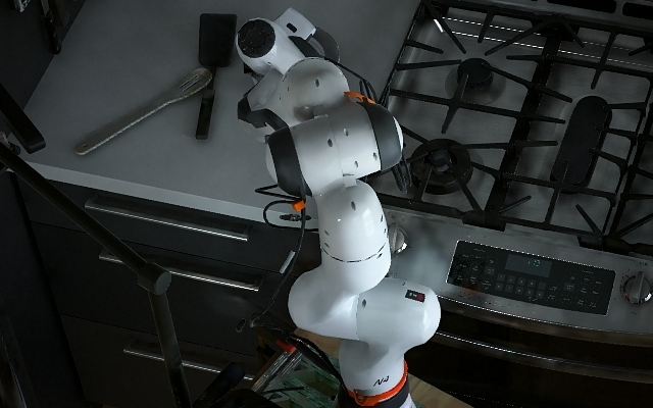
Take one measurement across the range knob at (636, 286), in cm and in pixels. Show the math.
Physical size: about 5.2 cm
Edges: (630, 277), (646, 301)
Apparent size = sqrt((646 - 630)^2 + (301 - 277)^2) = 29 px
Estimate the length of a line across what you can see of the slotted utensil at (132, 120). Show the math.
Physical size: about 30.7 cm
Edges: (79, 154), (210, 71)
Apparent size = sqrt((210 - 79)^2 + (154 - 71)^2) = 155 px
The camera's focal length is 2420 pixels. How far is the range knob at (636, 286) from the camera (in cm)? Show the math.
Distance from the camera = focal length * physical size / apparent size = 2420 * 5.2 / 29 = 433.9 cm
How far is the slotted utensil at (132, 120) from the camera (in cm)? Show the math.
Distance from the camera = focal length * physical size / apparent size = 2420 * 30.7 / 155 = 479.3 cm
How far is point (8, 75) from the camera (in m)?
4.61
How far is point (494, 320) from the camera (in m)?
4.32
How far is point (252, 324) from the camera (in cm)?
407.4
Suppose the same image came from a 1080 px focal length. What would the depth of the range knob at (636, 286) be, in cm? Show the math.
Distance from the camera = focal length * physical size / apparent size = 1080 * 5.2 / 29 = 193.7 cm
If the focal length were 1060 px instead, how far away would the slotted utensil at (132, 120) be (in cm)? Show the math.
Distance from the camera = focal length * physical size / apparent size = 1060 * 30.7 / 155 = 209.9 cm
